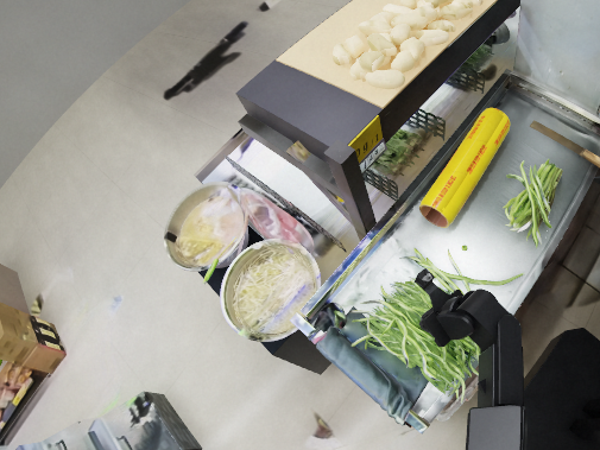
Give me the depth of the spot at pixel x=555, y=138. Tell me briefly.
Around 935mm.
I'd like the distance from the camera to the spot at pixel x=466, y=223. Tell me briefly.
Roughly 916mm.
Looking at this photo, what's the depth of the pink bag near x=259, y=209? Answer in a sentence.
Its depth is about 1289mm.
Determine whether the spot at pixel x=391, y=160 or the spot at pixel x=548, y=246 is closer to the camera. Answer in a sentence.
The spot at pixel x=548, y=246 is closer to the camera.
Range to the spot at pixel x=254, y=211? Tell me briefly.
About 1301mm.
What depth does the camera see the spot at pixel x=510, y=94 at? Answer in a sentence.
It's about 1058mm away.
